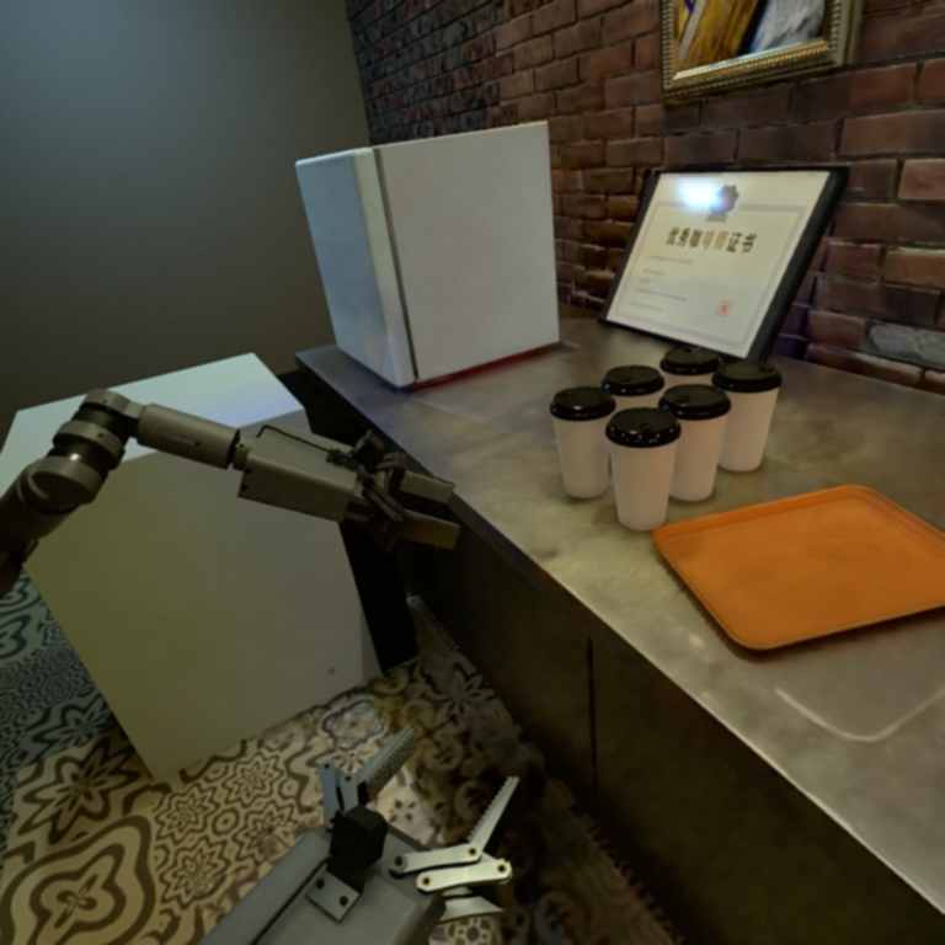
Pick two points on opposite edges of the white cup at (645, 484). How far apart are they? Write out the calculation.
Actual span ≈ 6.9 cm
Edges: (614, 484), (670, 484)
Span in pixels = 670 − 614 = 56 px
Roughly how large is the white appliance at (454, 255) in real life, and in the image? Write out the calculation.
Actual span ≈ 58.4 cm
Edges: (321, 276), (553, 241)
Span in pixels = √((553 − 321)² + (276 − 241)²) = 235 px
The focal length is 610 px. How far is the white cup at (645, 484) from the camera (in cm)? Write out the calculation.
Depth = focal length × actual span ÷ span in pixels = 610 × 6.9 ÷ 56 = 75.2 cm
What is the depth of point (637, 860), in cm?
103.9
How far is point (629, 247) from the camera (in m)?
1.57
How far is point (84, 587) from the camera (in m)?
1.22
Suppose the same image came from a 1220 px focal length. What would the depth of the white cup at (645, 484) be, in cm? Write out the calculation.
Depth = focal length × actual span ÷ span in pixels = 1220 × 6.9 ÷ 56 = 150.3 cm
